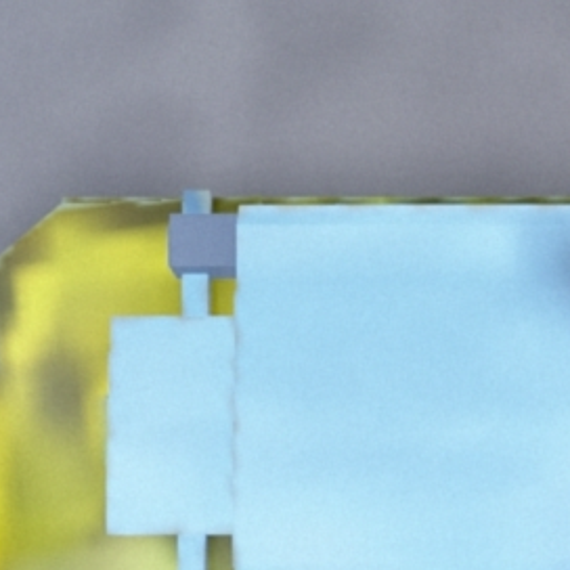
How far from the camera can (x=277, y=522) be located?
0.269 ft

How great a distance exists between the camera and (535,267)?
0.277ft

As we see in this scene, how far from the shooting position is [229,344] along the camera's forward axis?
8.5cm

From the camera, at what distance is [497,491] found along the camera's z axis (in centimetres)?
8.2

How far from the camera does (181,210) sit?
0.300 ft

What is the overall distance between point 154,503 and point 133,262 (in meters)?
0.015

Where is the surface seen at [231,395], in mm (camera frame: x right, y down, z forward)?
(-3, 6, 84)

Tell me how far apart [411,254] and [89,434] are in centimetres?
2.2

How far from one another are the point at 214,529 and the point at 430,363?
0.015m

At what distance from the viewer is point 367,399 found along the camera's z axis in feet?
0.271

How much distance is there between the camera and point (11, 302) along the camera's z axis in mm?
91

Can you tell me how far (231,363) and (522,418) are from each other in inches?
0.64

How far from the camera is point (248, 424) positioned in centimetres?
8.3

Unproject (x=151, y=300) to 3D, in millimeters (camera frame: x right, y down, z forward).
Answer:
(-8, 1, 91)

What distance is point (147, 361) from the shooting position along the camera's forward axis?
0.279 ft

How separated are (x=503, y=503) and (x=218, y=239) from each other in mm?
22

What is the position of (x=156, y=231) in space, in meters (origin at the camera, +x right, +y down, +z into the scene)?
(-0.008, -0.003, 0.091)
